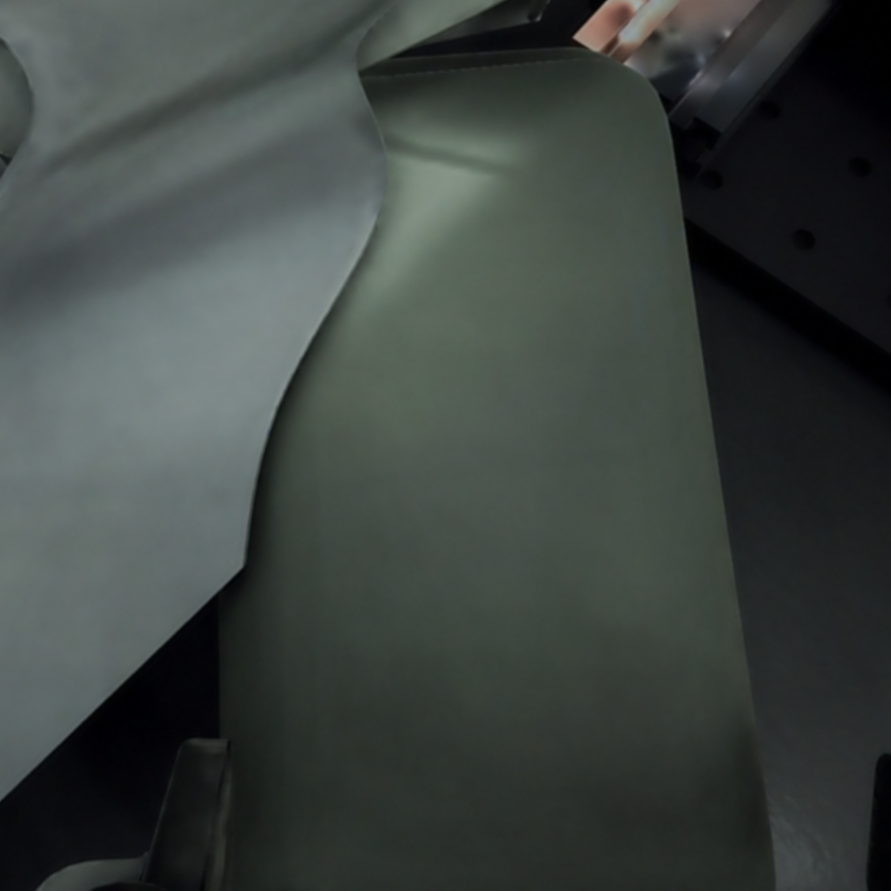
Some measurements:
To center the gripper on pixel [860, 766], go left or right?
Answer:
Right.
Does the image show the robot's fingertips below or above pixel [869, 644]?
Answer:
Below.
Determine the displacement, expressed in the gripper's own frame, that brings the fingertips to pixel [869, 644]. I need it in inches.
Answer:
Right: 3.5 in / down: 0.4 in / forward: 3.1 in.
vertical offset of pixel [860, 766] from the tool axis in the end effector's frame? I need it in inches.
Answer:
Down: 1.3 in.
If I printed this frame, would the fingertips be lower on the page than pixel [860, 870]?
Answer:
No.
